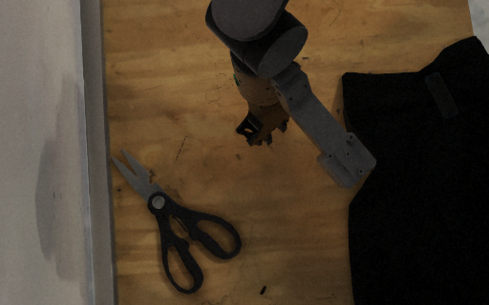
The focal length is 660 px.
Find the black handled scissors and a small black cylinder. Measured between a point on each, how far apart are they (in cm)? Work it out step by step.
Black handled scissors: pixel (147, 190), depth ≈ 85.4 cm
Small black cylinder: pixel (452, 110), depth ≈ 82.8 cm
Offset in the image plane ≈ 40.0 cm
Depth offset = 85.4 - 82.8 = 2.6 cm
Distance = √(offset in the image plane² + depth offset²) = √(40.0² + 2.6²) = 40.1 cm
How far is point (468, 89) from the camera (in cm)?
86.2
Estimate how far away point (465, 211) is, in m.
0.825
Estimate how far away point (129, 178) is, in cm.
85.8
